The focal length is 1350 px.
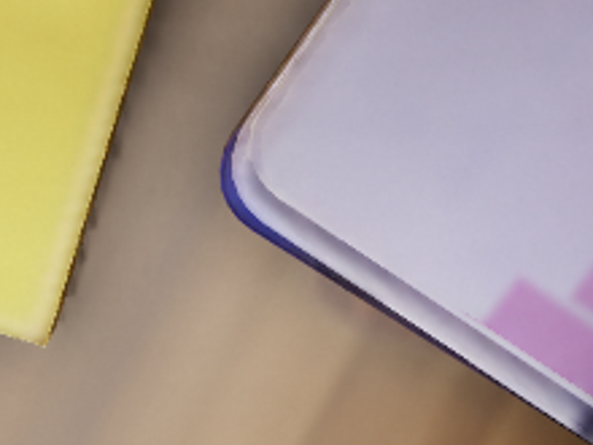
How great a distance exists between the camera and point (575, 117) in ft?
0.471

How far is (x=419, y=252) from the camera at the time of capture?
0.149 m

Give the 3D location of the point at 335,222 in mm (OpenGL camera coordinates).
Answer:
(4, 0, -148)

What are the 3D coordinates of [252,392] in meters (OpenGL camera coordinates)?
(-0.005, -0.021, -0.170)

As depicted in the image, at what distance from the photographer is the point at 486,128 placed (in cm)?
14.4

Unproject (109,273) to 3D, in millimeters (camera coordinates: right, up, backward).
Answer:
(-23, -6, -166)

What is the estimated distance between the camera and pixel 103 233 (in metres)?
0.164

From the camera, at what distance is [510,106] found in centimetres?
14.3

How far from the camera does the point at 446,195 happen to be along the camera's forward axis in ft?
0.481

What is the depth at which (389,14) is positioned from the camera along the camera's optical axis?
14.1 centimetres

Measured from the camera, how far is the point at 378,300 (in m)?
0.160

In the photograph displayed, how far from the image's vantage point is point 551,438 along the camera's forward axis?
0.171 m

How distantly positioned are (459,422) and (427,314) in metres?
0.022
